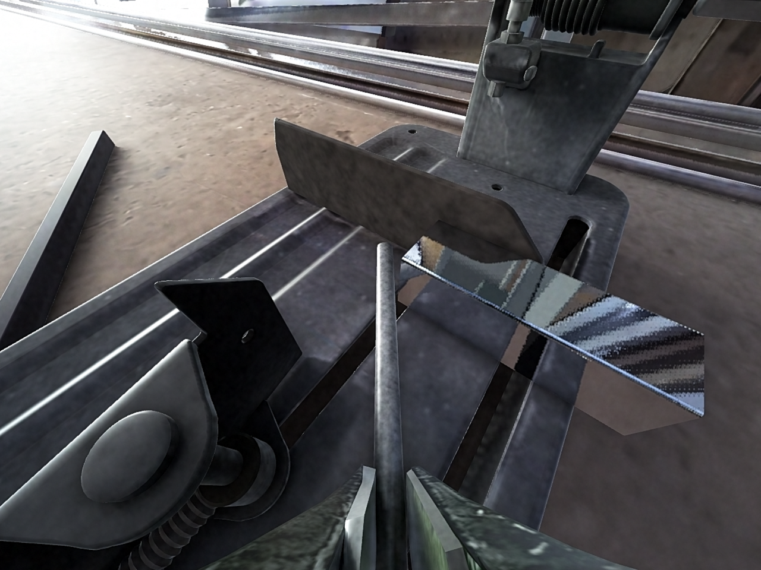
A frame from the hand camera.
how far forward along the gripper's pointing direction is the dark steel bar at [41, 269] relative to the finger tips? 177 mm
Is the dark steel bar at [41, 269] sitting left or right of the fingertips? left
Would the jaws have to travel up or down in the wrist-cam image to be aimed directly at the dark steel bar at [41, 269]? up
